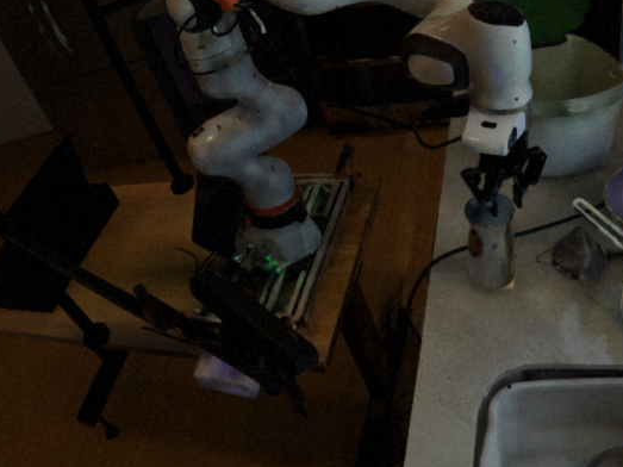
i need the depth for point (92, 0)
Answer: 52.3 in.
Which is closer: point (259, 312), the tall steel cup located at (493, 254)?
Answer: Point (259, 312).
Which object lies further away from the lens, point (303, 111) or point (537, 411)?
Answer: Point (303, 111).
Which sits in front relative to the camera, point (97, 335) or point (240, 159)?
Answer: Point (240, 159).
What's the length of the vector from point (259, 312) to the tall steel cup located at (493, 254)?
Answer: 18.5 in.
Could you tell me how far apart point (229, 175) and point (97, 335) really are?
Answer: 22.2 in.
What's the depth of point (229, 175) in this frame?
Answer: 45.5 in.
